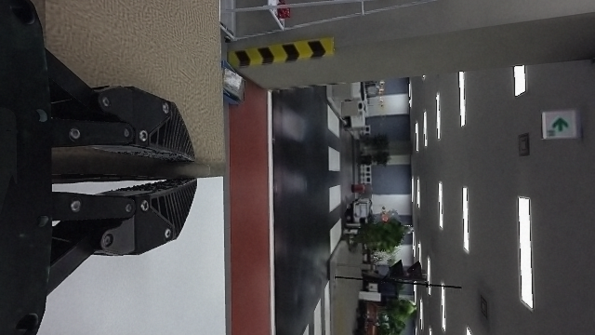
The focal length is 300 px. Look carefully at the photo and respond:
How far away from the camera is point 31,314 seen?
0.218 feet

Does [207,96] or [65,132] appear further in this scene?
[207,96]

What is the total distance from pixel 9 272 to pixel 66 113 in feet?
0.183

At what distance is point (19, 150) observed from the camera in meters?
0.064

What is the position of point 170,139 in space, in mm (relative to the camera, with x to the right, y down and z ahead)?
(-66, -15, 154)

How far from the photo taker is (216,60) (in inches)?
8.94

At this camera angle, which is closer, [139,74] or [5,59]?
[5,59]

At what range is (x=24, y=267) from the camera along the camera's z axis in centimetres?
6.4

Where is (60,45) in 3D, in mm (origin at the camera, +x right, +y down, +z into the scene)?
(-122, -63, 152)

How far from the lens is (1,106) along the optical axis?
60 millimetres

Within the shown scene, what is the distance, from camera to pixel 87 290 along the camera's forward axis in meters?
0.298

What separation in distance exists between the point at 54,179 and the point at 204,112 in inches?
3.86

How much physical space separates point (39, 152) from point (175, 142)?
0.305ft

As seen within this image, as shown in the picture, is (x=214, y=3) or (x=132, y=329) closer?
(x=214, y=3)

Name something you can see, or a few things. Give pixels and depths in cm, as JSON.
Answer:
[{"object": "rack", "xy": [230, 11], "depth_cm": 178.8}, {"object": "crumpled whitish package", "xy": [227, 81], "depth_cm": 205.1}]

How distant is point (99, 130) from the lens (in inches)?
4.12

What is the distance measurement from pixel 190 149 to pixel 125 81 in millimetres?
54

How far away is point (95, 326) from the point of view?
1.002 ft
